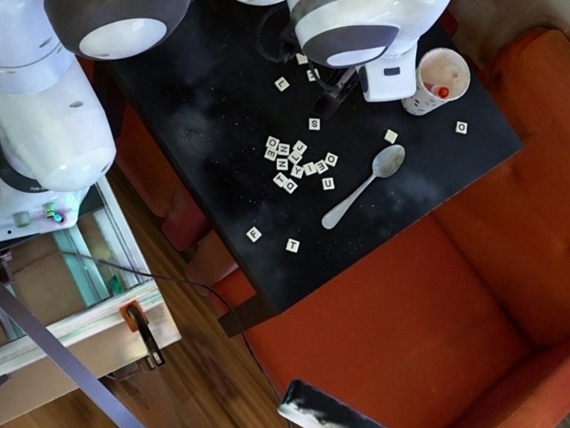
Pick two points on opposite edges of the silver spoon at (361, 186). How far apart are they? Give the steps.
Physical span ~ 19.7 cm
Endpoints: (323, 226), (402, 146)
Span in pixels = sqrt((402 - 323)**2 + (226 - 146)**2) = 112 px
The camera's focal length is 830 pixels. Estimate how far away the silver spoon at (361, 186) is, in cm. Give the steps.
Distance from the camera = focal length * physical span / span in pixels = 830 * 19.7 / 112 = 146.0 cm
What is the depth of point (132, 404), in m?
2.175
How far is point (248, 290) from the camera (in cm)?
180.8
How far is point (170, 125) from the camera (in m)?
1.366
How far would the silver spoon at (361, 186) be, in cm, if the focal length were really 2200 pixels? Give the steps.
Distance from the camera = focal length * physical span / span in pixels = 2200 * 19.7 / 112 = 387.0 cm
